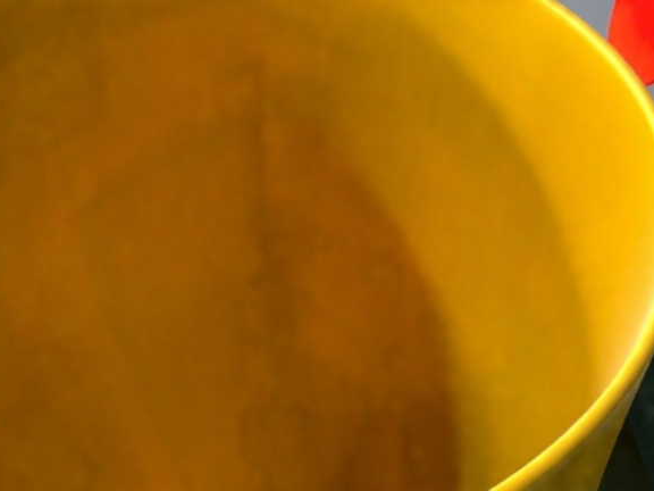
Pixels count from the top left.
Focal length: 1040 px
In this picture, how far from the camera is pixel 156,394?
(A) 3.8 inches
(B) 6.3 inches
(B)
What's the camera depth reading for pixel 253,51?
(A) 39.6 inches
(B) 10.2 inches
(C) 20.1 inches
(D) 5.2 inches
(D)
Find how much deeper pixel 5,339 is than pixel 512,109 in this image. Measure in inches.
0.8 inches
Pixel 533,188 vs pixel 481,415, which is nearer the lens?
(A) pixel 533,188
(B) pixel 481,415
(A)
